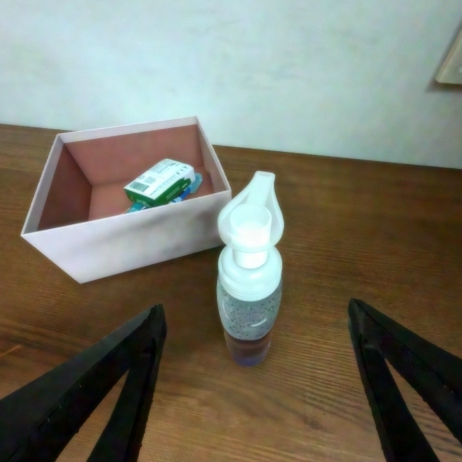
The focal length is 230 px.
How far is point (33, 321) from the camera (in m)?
0.247
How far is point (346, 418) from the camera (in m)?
0.199
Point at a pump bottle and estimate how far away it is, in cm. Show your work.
Position in the image: (259, 318)
Edge pixels: (220, 319), (275, 320)
Apparent size = sqrt((275 - 220)^2 + (320 - 319)^2) = 55 px
Physical size ≈ 3.6 cm
Distance from the camera = focal length * physical size / apparent size = 230 * 3.6 / 55 = 15.1 cm
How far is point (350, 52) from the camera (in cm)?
33.7
